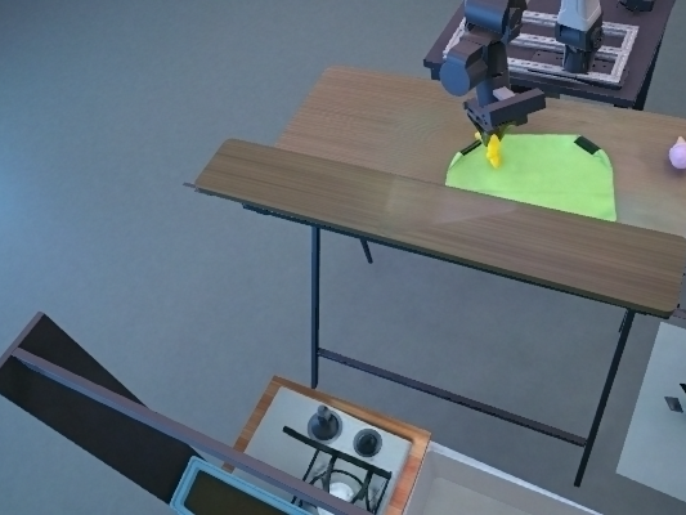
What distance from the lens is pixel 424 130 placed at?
1.254 metres

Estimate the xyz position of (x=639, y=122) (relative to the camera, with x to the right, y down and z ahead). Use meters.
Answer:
(0.558, -0.253, 1.165)

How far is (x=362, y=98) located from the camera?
1.344 metres

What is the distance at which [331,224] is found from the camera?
997mm

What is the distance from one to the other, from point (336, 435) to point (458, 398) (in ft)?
1.826

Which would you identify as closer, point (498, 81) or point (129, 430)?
point (129, 430)

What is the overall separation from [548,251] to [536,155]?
33.5 cm

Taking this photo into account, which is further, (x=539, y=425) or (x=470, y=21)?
(x=539, y=425)

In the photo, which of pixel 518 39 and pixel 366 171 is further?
pixel 518 39

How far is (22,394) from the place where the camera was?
0.641 meters

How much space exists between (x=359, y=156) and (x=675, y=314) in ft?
2.137

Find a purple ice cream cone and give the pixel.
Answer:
(678, 155)

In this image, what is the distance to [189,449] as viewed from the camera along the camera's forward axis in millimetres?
960

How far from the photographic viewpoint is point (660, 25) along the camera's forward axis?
1369mm

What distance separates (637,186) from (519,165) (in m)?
0.206

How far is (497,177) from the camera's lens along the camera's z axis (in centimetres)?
114.8

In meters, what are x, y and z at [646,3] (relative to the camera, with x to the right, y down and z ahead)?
(0.679, -0.568, 1.382)

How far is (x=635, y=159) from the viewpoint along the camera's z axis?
1117 millimetres
